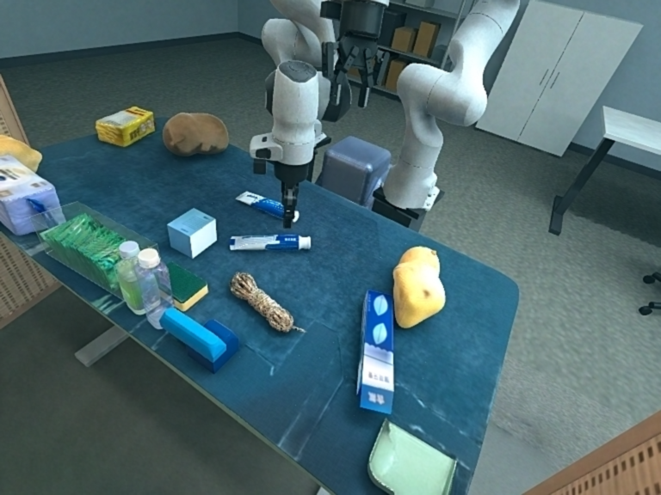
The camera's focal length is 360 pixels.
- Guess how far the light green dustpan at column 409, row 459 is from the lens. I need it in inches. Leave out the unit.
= 23.0
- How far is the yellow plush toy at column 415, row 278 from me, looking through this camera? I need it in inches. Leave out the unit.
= 29.7
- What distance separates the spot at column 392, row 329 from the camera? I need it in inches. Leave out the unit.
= 28.4
